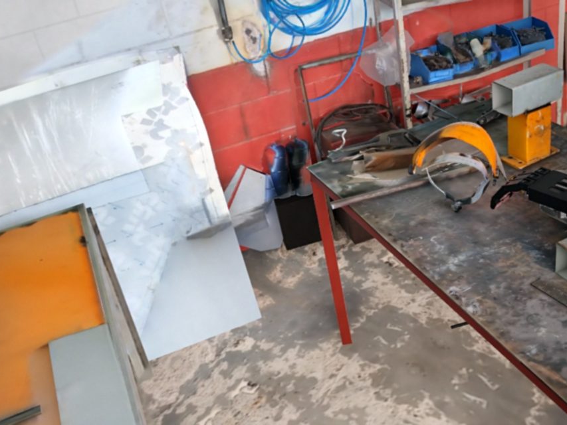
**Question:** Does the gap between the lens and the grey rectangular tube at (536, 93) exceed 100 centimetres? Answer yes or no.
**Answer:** yes

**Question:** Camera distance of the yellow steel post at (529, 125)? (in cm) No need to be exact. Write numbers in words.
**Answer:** two hundred fourteen centimetres

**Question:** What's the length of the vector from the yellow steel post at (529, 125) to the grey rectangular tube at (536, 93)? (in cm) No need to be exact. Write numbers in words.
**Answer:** eleven centimetres

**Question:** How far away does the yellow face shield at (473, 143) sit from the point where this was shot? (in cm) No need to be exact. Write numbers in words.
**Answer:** one hundred ninety-nine centimetres

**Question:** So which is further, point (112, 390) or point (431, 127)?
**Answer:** point (431, 127)

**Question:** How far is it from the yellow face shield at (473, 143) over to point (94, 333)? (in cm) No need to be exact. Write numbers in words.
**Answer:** one hundred twenty-three centimetres

